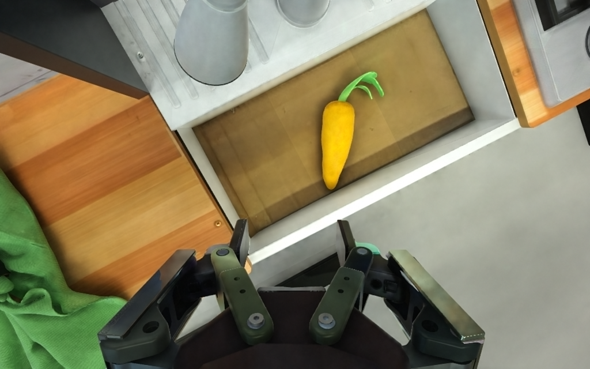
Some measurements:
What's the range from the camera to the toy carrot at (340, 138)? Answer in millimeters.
366mm or so.

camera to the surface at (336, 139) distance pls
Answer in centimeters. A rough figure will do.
Looks like 37cm.

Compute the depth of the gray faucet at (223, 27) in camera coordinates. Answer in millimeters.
The depth is 131mm.

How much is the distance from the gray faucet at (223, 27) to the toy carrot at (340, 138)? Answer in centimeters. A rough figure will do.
Close to 25cm.

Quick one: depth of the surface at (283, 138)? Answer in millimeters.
About 403mm from the camera.

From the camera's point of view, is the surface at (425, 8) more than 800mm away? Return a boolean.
False

